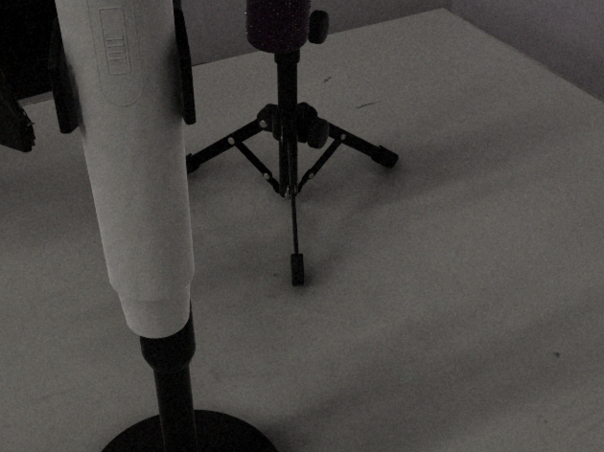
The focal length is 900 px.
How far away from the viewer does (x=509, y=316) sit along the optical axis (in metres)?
0.595

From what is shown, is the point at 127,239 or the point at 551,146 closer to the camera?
the point at 127,239

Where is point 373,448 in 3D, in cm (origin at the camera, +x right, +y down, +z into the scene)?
(4.0, 12.5, 50.4)

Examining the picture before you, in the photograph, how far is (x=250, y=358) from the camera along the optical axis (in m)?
0.562

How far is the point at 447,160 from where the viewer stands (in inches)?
29.61

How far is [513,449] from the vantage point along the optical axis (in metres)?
0.504

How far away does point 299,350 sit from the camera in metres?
0.568

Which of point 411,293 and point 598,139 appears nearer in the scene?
point 411,293

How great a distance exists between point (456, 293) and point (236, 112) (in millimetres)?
304

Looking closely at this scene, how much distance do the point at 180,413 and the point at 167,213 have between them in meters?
0.157

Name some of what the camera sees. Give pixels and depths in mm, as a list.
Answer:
- white microphone (108,48): 252 mm

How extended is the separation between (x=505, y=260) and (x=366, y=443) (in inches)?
7.84

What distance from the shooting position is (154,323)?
0.324 m

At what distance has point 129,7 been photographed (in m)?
0.247

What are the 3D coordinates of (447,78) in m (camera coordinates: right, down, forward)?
(0.137, -0.141, 0.872)

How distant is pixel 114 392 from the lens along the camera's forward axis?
537 millimetres

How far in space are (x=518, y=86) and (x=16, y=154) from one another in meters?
0.461
